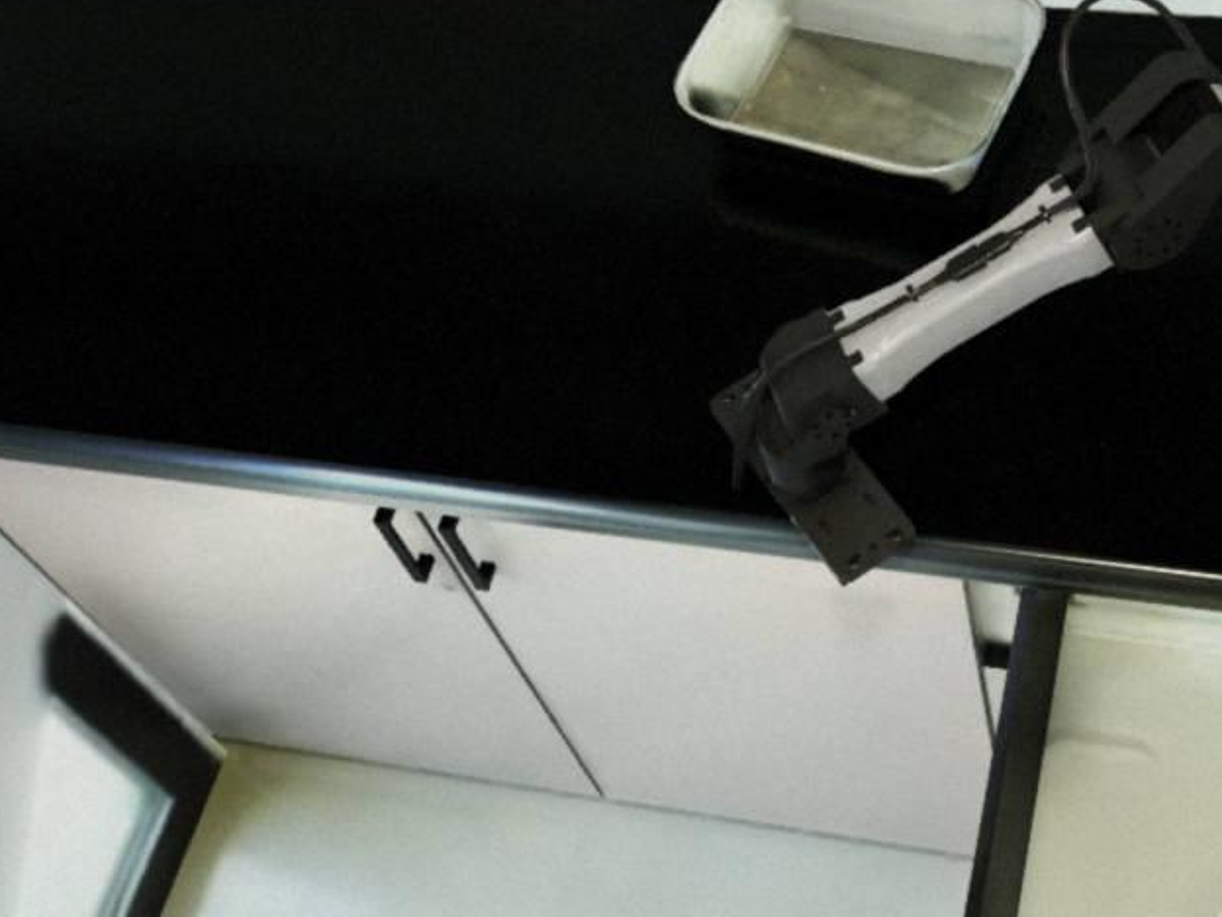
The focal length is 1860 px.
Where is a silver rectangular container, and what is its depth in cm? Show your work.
Location: (821, 16)
Opposite edges: (707, 22), (1012, 97)
Apparent size = √((1012 − 707)² + (97 − 22)²) = 314 px
Physical size ≈ 27.9 cm
Depth = focal length × physical size ÷ apparent size = 1860 × 27.9 ÷ 314 = 165.3 cm
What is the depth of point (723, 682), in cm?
179.0
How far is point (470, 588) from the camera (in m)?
1.727
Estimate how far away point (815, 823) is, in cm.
208.1
